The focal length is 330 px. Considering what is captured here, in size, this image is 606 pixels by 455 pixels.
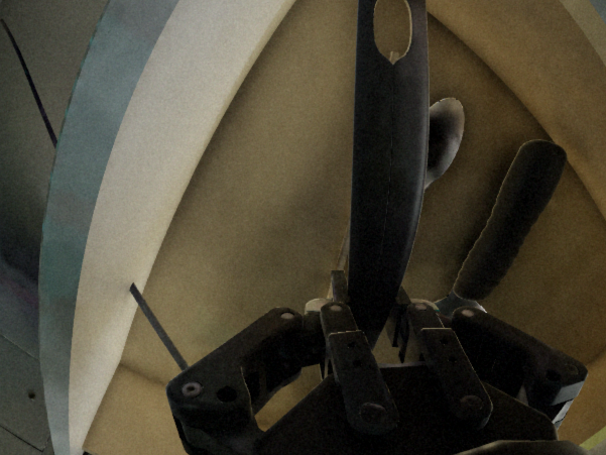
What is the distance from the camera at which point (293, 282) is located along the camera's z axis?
0.21 metres

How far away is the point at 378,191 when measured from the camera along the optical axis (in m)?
0.11

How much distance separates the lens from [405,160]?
0.11 metres

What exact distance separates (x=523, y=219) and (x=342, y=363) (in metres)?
0.13

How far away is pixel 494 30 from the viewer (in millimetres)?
101

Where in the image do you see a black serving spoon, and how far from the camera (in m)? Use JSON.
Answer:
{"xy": [384, 245], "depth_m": 0.123}

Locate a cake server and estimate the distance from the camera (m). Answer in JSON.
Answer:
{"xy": [526, 171], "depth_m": 0.140}

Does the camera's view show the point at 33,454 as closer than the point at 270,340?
No

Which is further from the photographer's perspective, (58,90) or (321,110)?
(58,90)

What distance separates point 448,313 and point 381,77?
17.2cm

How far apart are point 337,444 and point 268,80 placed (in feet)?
0.49

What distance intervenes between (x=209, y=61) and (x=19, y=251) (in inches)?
63.44

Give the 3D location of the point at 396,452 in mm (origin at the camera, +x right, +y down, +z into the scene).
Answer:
(21, 49, 60)

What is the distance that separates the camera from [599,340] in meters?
0.24

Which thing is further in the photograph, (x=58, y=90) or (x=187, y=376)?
(x=58, y=90)

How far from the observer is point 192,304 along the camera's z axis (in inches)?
8.56

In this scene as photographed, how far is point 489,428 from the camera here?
2.48 inches

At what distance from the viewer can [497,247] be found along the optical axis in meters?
0.16

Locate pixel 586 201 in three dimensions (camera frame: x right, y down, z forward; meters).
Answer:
(0.198, -0.022, 0.174)
